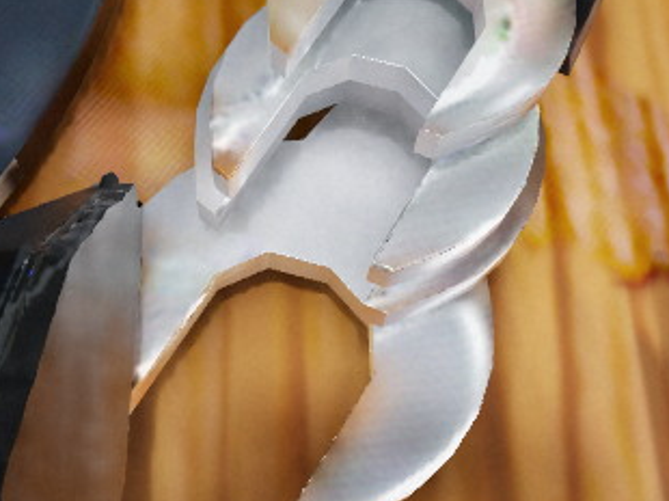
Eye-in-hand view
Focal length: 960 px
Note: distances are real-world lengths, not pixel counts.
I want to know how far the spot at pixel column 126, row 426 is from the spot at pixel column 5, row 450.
The spot at pixel column 126, row 426 and the spot at pixel column 5, row 450 sit about 0.03 meters from each other.
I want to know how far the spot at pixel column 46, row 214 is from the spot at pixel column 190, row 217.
The spot at pixel column 46, row 214 and the spot at pixel column 190, row 217 sit about 0.02 meters from each other.
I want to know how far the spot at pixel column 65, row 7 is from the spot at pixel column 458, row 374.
The spot at pixel column 65, row 7 and the spot at pixel column 458, row 374 sit about 0.07 meters from each other.
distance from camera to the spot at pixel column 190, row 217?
Relative to the camera, the spot at pixel column 190, row 217 sits at a depth of 0.11 meters.
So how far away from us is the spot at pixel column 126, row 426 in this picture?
The distance between the lens and the spot at pixel column 126, row 426 is 0.10 meters.
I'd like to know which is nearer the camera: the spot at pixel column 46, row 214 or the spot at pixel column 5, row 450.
Checking the spot at pixel column 46, row 214 against the spot at pixel column 5, row 450, the one with less depth is the spot at pixel column 5, row 450.
